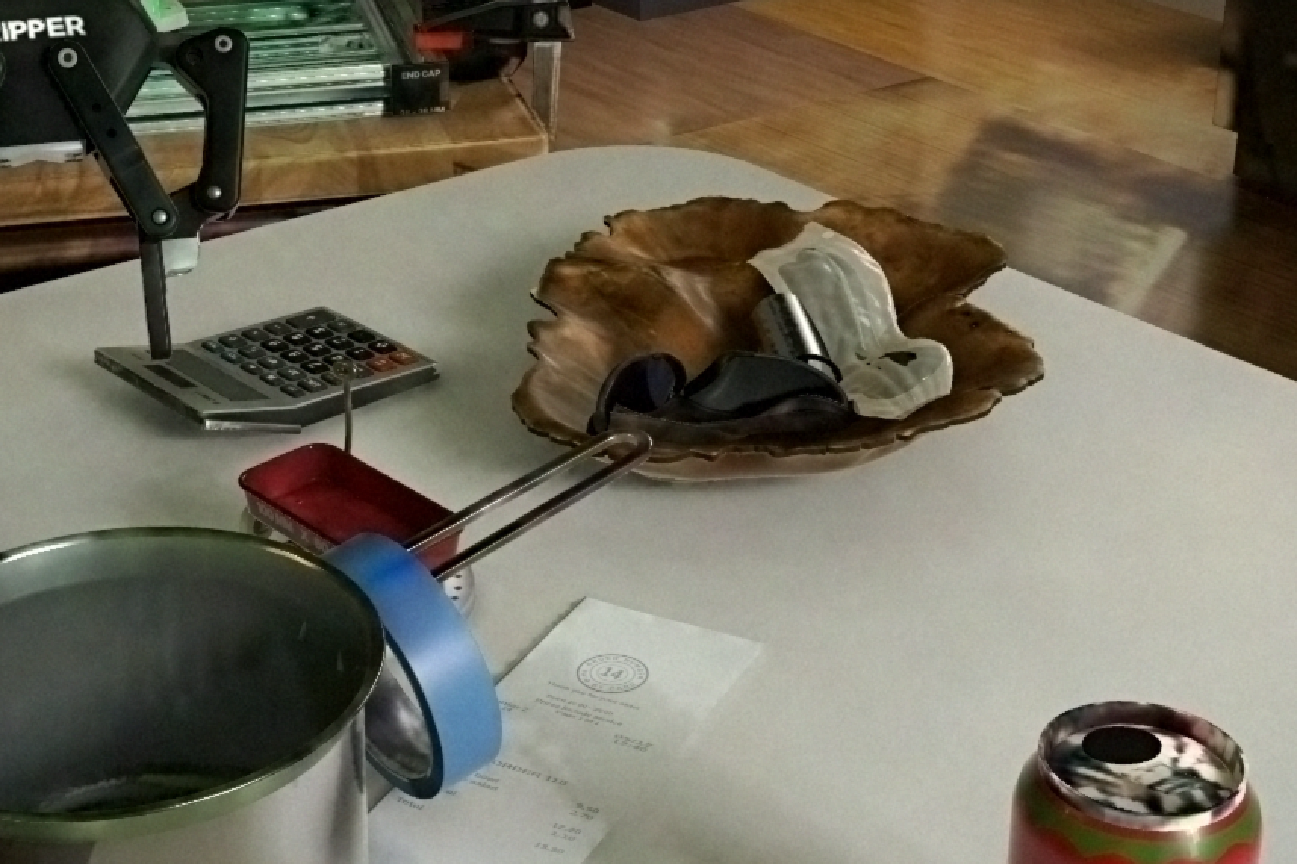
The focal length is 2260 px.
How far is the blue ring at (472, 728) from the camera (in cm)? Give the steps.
Physical span ≈ 8.8 cm
Opposite edges: (388, 537), (446, 791)
Span in the image = √((446 − 388)² + (791 − 537)²) = 261 px
Distance from the camera = focal length × physical span ÷ span in the image = 2260 × 8.8 ÷ 261 = 76.2 cm
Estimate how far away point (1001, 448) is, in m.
1.047
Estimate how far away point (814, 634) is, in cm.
90.7
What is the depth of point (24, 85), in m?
0.710
